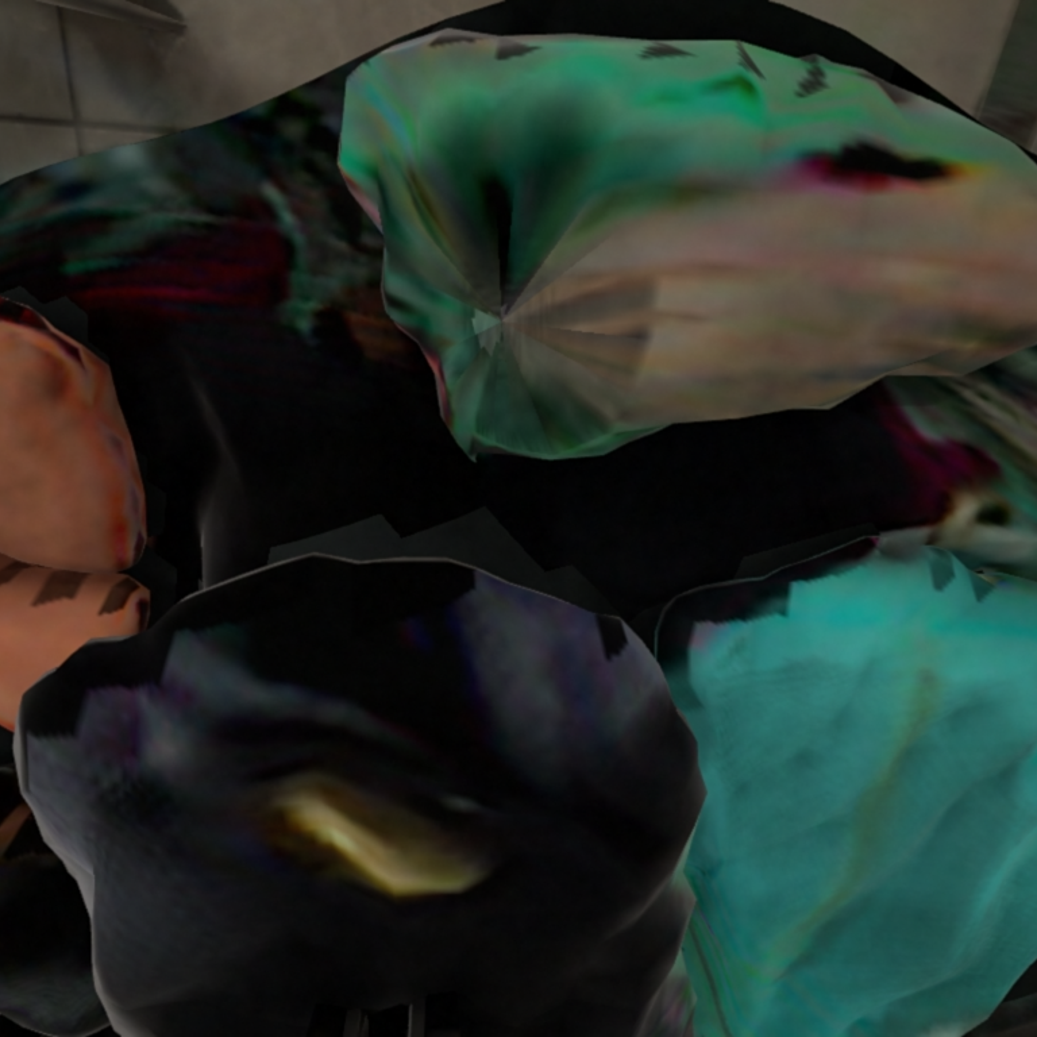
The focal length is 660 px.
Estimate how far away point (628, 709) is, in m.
0.091
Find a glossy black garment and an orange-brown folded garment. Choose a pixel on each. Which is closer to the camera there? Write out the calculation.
Glossy black garment: pixel (515, 766), depth ≈ 8.3 cm
Orange-brown folded garment: pixel (14, 473), depth ≈ 16.9 cm
Comparison: 8.3 < 16.9
Closer to the camera: glossy black garment
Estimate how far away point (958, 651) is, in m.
0.134
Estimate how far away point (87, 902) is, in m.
0.106
